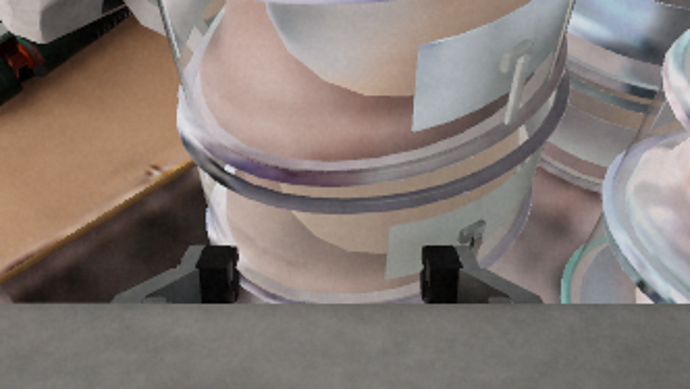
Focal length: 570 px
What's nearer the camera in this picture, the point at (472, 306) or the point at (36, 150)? the point at (472, 306)
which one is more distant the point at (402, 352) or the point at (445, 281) the point at (445, 281)
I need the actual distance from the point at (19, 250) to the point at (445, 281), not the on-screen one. about 8.7 inches
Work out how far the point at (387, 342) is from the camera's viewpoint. about 4.6 inches
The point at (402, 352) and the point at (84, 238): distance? about 9.1 inches
